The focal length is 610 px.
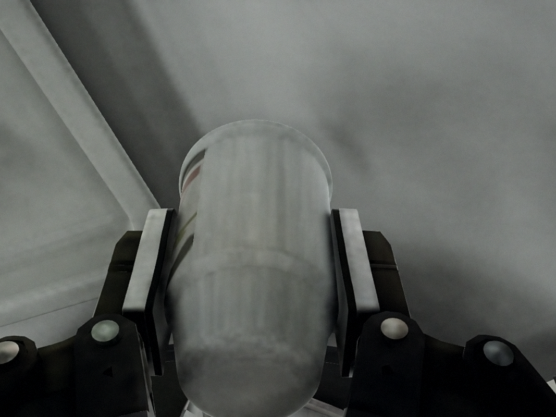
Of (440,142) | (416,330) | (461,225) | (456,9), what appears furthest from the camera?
(461,225)

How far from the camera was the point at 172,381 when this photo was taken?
0.31 meters

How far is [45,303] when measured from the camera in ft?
0.79

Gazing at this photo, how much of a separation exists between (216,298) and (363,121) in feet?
0.41

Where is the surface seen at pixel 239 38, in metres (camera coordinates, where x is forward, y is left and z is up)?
(0.208, 0.013, 0.058)

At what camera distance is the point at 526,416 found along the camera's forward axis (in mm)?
104

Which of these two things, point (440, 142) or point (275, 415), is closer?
point (275, 415)

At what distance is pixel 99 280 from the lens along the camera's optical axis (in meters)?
0.23

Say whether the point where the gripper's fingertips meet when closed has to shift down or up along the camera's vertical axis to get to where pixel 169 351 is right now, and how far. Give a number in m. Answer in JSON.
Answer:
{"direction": "down", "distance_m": 0.043}

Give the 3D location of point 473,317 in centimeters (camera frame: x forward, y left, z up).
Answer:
(28.9, -9.2, -5.1)

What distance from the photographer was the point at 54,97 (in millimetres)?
188

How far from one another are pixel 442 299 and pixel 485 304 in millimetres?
21

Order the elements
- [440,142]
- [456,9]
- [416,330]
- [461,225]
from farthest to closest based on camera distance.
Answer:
[461,225] → [440,142] → [456,9] → [416,330]

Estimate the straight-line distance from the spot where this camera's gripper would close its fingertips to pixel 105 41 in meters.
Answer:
0.10

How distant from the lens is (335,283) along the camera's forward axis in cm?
13.6

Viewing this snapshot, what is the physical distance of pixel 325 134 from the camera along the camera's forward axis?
0.23 m

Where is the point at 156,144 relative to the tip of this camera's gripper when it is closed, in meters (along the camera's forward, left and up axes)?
(0.070, 0.040, 0.032)

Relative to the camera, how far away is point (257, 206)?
13.5cm

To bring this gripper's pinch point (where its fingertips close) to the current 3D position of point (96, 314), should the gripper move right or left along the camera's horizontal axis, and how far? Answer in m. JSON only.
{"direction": "left", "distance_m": 0.032}

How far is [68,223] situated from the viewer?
0.25 meters

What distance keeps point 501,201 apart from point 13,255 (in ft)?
0.67

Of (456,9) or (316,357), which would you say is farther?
(456,9)

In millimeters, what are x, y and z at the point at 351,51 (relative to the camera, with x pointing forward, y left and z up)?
(211, -26, 54)

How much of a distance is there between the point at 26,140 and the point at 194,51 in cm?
7.2

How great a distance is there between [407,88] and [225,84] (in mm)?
65

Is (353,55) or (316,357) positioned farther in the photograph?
(353,55)
